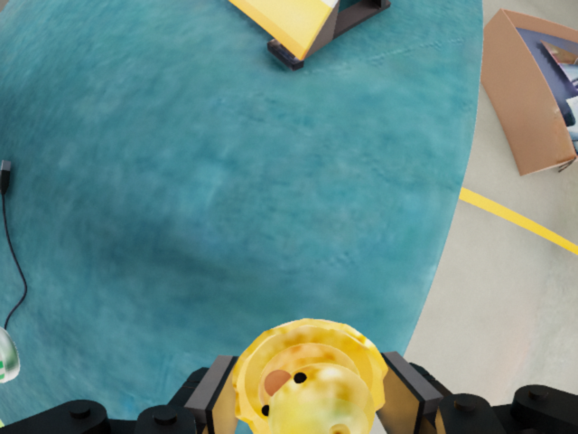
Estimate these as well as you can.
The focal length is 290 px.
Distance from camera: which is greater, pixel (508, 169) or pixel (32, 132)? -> pixel (508, 169)
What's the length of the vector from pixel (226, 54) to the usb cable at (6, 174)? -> 9.8 inches
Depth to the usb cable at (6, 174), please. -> 7.3 inches
